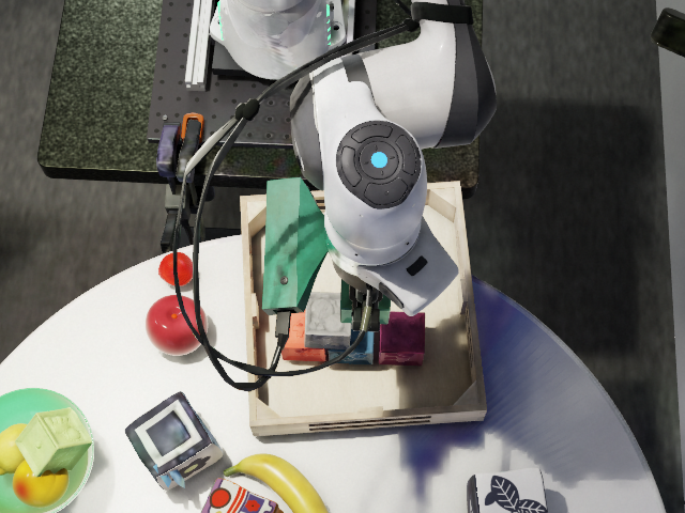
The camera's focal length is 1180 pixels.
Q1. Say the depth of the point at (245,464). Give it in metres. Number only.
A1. 1.39

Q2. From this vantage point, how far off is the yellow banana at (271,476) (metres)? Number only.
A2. 1.37

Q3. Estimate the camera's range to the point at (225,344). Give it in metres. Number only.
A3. 1.47

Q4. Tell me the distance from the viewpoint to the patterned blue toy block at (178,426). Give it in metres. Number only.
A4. 1.35

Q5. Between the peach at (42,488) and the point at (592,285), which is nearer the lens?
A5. peach at (42,488)

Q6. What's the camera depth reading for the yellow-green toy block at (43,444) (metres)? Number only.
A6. 1.34

